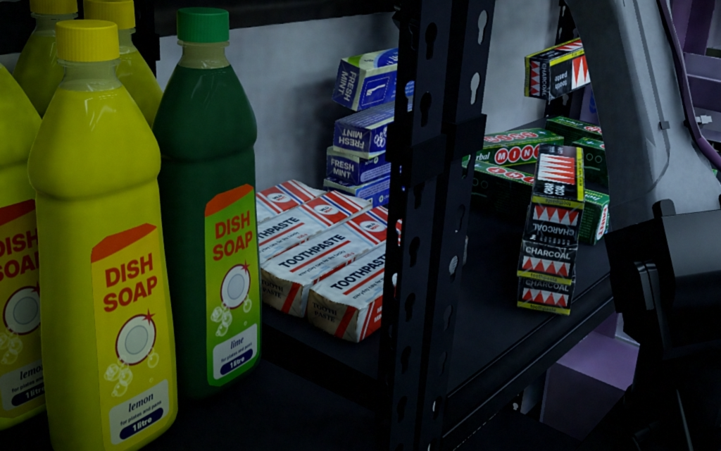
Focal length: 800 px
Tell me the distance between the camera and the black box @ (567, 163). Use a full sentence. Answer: The distance between the lens and the black box @ (567, 163) is 78.8 centimeters.
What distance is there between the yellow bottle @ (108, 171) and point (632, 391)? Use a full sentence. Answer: The segment joining the yellow bottle @ (108, 171) and point (632, 391) has a length of 38.0 centimeters.
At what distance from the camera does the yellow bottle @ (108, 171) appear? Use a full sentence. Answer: The estimated depth of the yellow bottle @ (108, 171) from the camera is 44.1 centimeters.
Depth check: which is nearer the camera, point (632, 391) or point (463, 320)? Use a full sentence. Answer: Looking at point (632, 391) and point (463, 320), the camera sits closer to point (632, 391).
